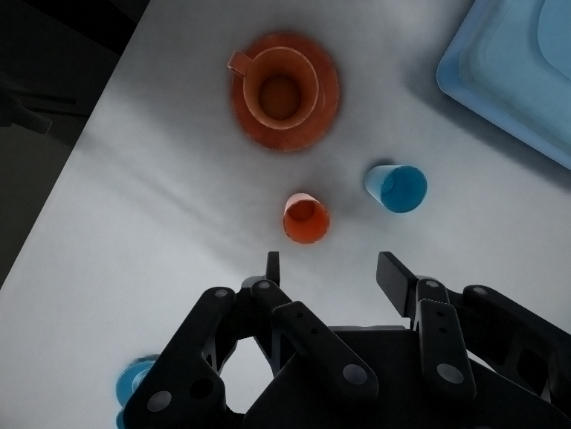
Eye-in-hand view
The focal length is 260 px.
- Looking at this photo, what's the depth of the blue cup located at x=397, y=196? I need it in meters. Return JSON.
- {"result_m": 0.25}
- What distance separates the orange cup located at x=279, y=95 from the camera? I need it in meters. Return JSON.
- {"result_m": 0.24}
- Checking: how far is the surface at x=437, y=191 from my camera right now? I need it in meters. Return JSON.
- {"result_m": 0.28}
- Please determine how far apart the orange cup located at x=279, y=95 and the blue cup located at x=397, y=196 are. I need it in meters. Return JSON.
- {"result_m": 0.15}
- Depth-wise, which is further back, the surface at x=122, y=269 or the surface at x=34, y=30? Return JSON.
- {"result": "surface at x=34, y=30"}
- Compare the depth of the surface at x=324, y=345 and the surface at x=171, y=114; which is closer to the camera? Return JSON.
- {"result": "surface at x=324, y=345"}
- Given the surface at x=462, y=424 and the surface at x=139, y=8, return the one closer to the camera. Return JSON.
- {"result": "surface at x=462, y=424"}
